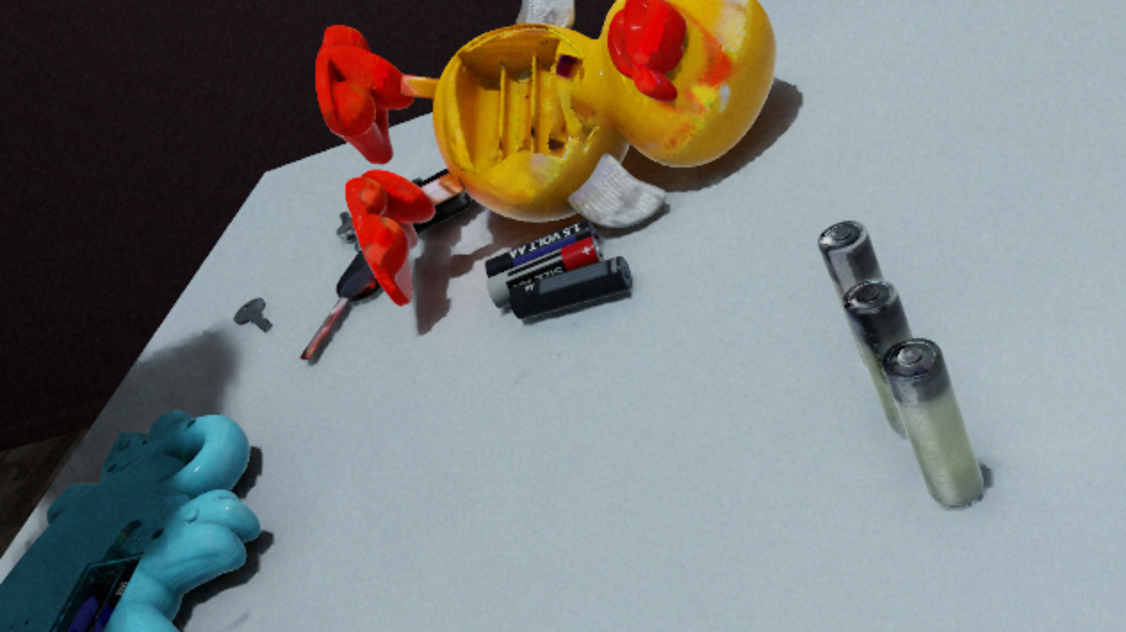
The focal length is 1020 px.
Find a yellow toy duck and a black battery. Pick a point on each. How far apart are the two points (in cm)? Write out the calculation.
Yellow toy duck: pixel (701, 79), depth ≈ 40.3 cm
Black battery: pixel (551, 287), depth ≈ 40.7 cm
Difference in the image plane ≈ 10.1 cm
Depth difference = 40.7 − 40.3 = 0.4 cm
Total distance = √(difference in the image plane² + depth difference²) = √(10.1² + 0.4²) = 10.1 cm
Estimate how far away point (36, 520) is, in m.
0.50
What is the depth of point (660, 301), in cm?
38.9
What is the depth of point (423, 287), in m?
0.48
